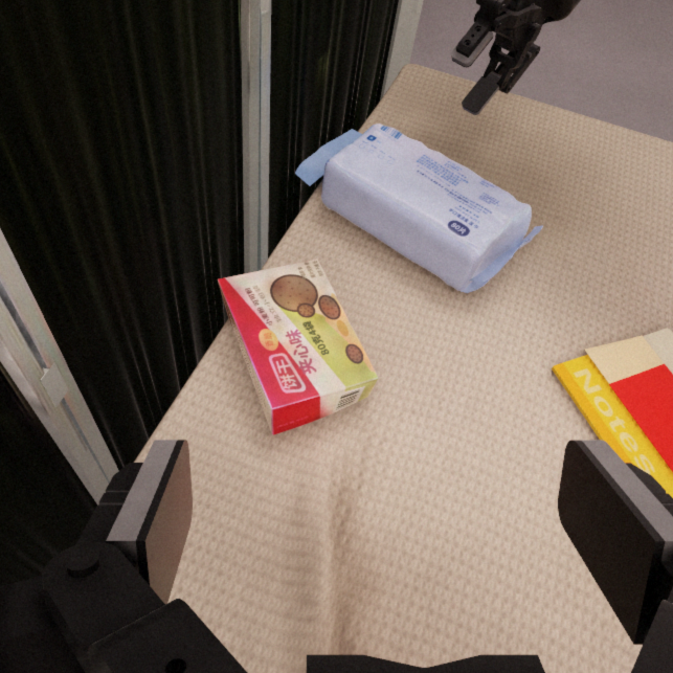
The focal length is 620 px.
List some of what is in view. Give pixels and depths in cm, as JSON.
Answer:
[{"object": "red strip", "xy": [652, 397], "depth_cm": 60.9}, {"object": "light blue wet wipes pack", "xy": [358, 182], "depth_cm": 65.6}]

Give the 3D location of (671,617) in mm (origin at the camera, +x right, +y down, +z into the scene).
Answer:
(43, 36, 83)

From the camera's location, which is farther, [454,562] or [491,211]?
[491,211]

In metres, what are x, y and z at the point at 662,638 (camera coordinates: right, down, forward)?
(0.040, 0.037, 0.079)

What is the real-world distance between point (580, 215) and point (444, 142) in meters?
0.19

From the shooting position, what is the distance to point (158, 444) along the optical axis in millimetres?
133

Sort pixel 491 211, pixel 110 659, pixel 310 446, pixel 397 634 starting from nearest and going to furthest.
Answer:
pixel 110 659 < pixel 397 634 < pixel 310 446 < pixel 491 211

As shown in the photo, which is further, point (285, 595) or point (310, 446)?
point (310, 446)

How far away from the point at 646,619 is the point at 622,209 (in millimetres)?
752

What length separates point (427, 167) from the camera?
2.209ft

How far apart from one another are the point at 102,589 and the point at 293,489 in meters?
0.45

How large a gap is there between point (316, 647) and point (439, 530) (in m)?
0.14

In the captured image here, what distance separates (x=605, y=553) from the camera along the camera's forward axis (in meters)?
0.12

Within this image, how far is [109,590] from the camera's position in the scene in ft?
0.30

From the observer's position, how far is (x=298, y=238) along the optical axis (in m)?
0.69

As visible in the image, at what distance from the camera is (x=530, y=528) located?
1.754 ft

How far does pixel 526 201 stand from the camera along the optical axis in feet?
2.50

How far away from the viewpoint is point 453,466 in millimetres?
558
